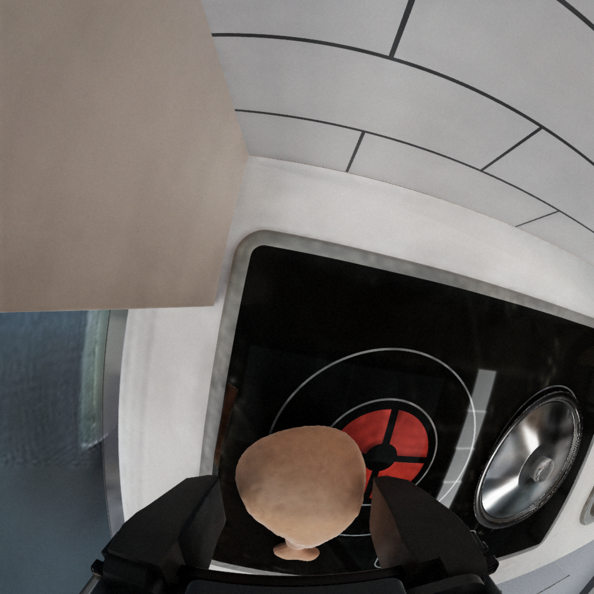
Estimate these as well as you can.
Operator: How far apart are the fingertips and the silver pot lid near (543,435)?
Robot: The distance separating the silver pot lid near (543,435) from the fingertips is 6.0 inches.
Operator: What's the lateral misalignment of the spot at (493,343) relative to the jaws?
Robot: Relative to the jaws, the side-to-side position of the spot at (493,343) is 3.9 inches to the right.
Operator: Which is closer to the manipulator's fingertips, the spot at (237,368) or the spot at (505,271)?
Robot: The fingertips lie closer to one of the spot at (237,368) and the spot at (505,271): the spot at (237,368).
Operator: Looking through the gripper camera, what's the vertical distance between the gripper's aim line and the spot at (493,343)?
Robot: Seen from the wrist camera, the spot at (493,343) sits off the gripper axis vertically, at 1.9 inches up.
